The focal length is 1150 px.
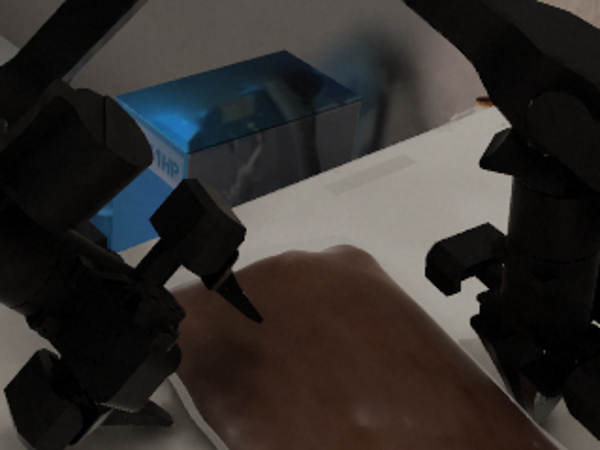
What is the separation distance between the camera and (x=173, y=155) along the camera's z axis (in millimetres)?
1681

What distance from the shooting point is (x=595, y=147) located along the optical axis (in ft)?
2.056

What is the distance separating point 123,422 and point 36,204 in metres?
0.188

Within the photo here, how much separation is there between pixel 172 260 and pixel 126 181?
97 mm

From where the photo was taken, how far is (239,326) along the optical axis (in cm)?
78.3

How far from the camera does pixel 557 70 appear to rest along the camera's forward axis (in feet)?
2.037

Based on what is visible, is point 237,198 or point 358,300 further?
point 237,198

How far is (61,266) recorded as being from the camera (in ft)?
2.107

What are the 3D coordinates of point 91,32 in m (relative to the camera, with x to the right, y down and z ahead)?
(-0.140, -0.129, 0.760)

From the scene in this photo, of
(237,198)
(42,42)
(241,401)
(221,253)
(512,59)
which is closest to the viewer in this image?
(512,59)

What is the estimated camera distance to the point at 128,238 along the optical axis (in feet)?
6.150

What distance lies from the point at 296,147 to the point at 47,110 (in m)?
1.209

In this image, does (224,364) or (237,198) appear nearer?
(224,364)

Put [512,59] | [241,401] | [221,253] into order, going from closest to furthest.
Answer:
[512,59] < [221,253] < [241,401]

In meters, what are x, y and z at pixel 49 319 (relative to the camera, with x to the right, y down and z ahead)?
(-0.141, 0.053, 0.647)

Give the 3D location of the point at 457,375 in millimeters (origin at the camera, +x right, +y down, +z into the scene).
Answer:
(102, 97, 753)

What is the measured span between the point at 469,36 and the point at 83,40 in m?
0.271

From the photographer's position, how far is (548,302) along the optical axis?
2.319ft

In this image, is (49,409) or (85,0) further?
(85,0)

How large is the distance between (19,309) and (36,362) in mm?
72

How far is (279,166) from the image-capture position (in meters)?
1.791

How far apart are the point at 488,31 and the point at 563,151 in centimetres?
7.9

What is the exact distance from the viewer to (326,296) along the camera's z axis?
80.7cm
